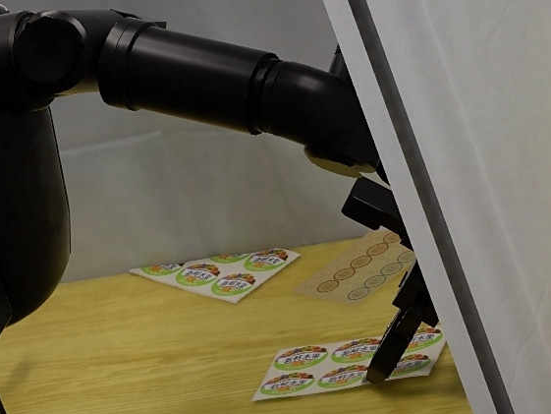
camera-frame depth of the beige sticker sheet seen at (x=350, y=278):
4.35 m.
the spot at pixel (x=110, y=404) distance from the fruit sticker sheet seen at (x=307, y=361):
0.25 m.
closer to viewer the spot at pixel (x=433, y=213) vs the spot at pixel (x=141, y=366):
The spot at pixel (x=433, y=213).
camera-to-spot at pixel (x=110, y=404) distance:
4.28 m.
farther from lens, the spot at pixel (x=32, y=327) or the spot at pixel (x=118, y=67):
The spot at pixel (x=32, y=327).
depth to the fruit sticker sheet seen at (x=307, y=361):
4.21 m.
